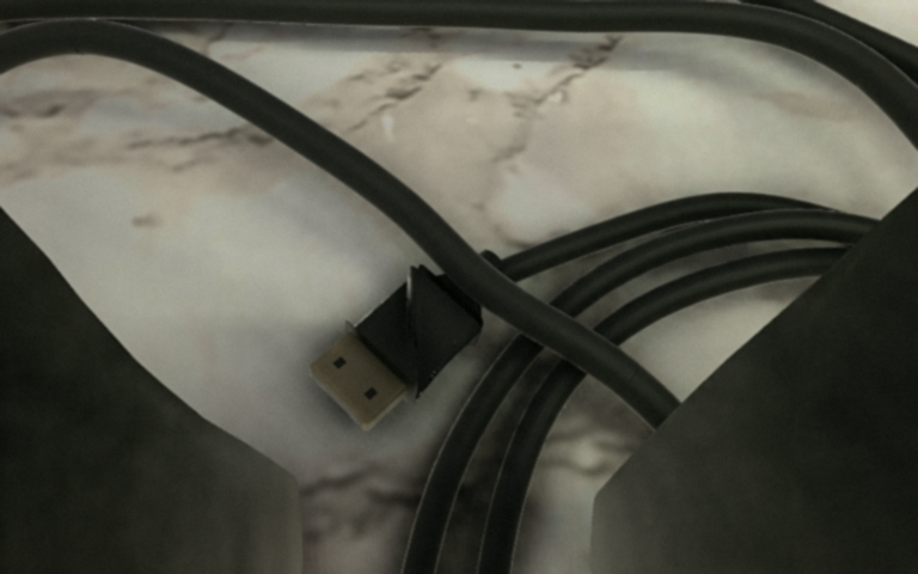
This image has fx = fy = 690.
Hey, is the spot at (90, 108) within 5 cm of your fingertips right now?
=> No
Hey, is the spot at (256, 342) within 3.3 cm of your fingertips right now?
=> No
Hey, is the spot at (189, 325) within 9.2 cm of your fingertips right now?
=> Yes
